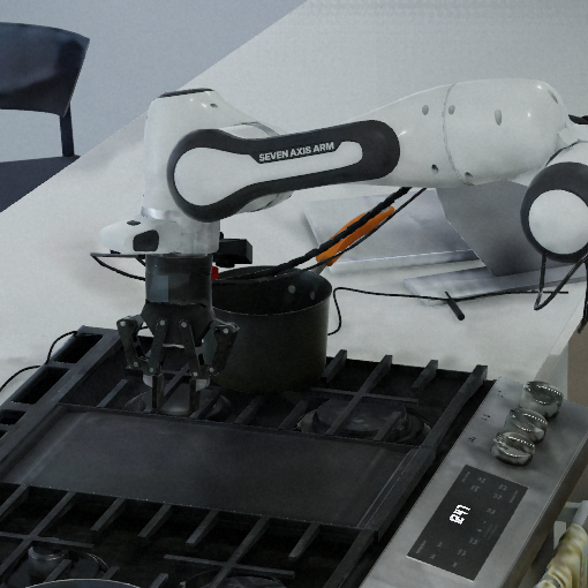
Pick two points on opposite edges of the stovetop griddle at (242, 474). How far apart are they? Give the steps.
Physical size ≈ 50.0 cm
Edge pixels: (2, 445), (410, 495)
Size in pixels = sqrt((410 - 2)^2 + (495 - 445)^2) = 411 px
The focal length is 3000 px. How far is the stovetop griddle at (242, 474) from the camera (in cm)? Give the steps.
Depth = focal length * physical size / size in pixels = 3000 * 50.0 / 411 = 365.0 cm
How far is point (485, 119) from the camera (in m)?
3.10
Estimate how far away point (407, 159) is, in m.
3.13
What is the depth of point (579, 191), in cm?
301.9
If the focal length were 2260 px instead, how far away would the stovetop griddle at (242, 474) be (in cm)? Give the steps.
Depth = focal length * physical size / size in pixels = 2260 * 50.0 / 411 = 274.9 cm
